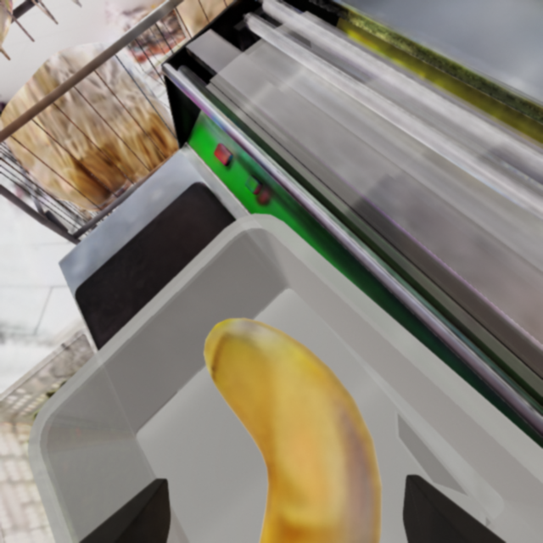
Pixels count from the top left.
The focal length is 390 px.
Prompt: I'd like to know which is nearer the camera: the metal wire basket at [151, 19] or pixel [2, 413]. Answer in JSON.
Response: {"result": "metal wire basket at [151, 19]"}

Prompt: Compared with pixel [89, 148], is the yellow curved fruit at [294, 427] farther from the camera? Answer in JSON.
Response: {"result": false}

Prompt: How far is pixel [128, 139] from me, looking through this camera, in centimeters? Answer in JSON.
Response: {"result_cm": 57.9}

